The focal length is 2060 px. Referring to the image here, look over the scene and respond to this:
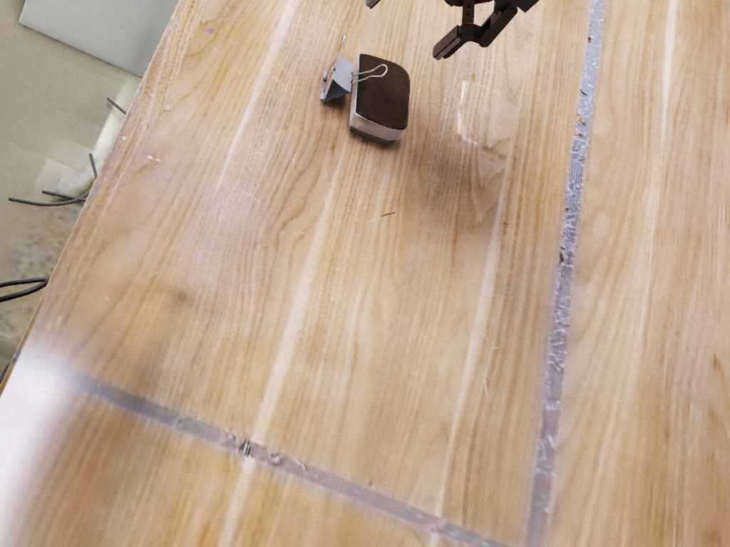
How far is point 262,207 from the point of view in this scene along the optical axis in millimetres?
2000

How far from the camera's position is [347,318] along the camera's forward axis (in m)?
1.933

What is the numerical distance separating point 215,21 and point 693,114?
0.599 m

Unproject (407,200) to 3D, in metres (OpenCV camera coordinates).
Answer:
(0.043, -0.074, 2.095)

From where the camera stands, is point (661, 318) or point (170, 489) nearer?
point (170, 489)

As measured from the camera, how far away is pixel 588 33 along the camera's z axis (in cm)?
245.9

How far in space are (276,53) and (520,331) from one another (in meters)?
0.417

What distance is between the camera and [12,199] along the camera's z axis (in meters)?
3.168

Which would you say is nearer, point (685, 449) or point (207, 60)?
point (685, 449)

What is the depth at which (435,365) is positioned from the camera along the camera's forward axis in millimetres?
1933

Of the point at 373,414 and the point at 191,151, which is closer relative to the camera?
the point at 373,414

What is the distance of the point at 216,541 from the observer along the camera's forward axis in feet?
5.506

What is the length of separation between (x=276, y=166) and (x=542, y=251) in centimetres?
29.2

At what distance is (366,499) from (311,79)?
57.1 centimetres

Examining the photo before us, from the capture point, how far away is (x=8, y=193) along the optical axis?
318.0cm

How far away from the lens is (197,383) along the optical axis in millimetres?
1797

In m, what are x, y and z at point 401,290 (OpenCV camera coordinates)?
(0.035, 0.017, 1.991)
